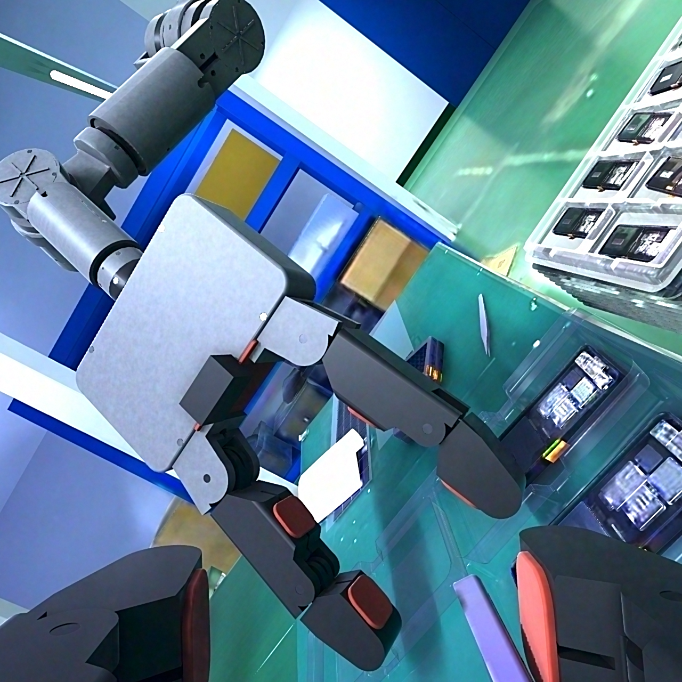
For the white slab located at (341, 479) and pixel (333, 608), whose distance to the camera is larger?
The white slab located at (341, 479).
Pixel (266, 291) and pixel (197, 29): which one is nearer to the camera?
Pixel (266, 291).
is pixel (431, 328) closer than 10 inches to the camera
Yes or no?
No.
